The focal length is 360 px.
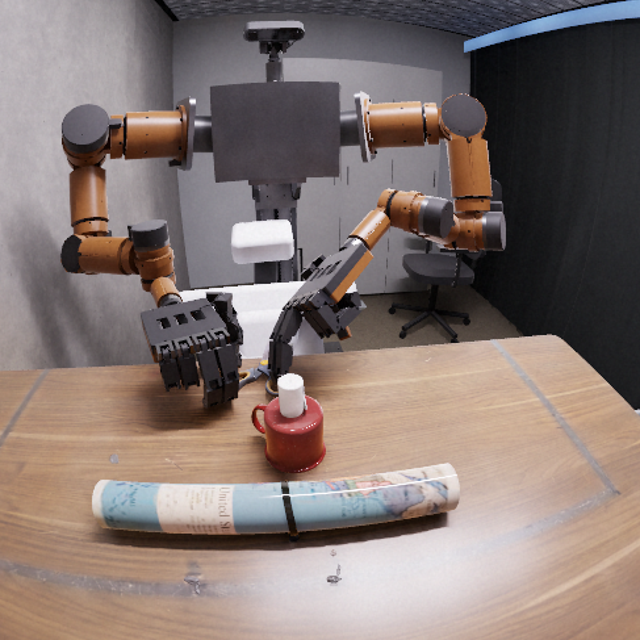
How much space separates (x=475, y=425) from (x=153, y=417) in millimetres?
549

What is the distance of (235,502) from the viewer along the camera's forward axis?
368 mm

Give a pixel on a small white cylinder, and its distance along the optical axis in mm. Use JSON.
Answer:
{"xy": [292, 385], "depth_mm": 450}

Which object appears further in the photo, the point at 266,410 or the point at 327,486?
the point at 266,410

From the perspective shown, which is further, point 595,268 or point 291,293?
point 595,268

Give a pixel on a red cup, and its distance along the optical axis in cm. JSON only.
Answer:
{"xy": [284, 448], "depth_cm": 46.0}

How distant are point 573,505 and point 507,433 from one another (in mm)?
172

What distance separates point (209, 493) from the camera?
1.227ft

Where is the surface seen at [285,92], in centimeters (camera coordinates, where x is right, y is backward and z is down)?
(-8.2, -81.1, -58.5)

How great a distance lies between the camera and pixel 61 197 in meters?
1.047

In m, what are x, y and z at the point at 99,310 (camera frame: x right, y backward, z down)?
(-0.962, -1.391, -0.048)

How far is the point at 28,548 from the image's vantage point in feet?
1.011

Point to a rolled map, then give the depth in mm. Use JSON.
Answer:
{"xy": [120, 510], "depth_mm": 345}

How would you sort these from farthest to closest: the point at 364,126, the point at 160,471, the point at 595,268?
the point at 595,268, the point at 364,126, the point at 160,471

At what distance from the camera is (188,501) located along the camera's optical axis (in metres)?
0.362

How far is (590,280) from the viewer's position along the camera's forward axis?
1.760 meters

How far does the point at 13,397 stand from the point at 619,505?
3.751ft

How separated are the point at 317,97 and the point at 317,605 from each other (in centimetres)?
102.5

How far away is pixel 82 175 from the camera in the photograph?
75.1cm

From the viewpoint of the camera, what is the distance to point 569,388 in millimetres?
630
